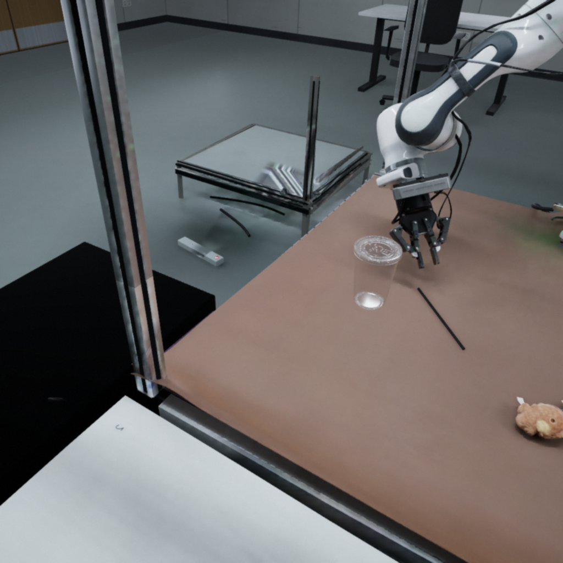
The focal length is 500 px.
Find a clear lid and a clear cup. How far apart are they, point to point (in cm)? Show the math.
Clear lid: pixel (389, 250), depth ≈ 104.3 cm
Clear cup: pixel (371, 293), depth ≈ 106.7 cm
Gap across the image ≈ 9.6 cm
Depth gap = 106.7 - 104.3 = 2.4 cm
Straight-line distance = sqrt(gap across the image^2 + depth gap^2) = sqrt(9.6^2 + 2.4^2) = 9.9 cm
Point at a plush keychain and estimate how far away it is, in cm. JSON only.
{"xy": [542, 422], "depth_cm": 82.5}
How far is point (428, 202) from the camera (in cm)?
109.5
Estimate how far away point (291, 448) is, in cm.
79.2
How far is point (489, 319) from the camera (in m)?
1.09
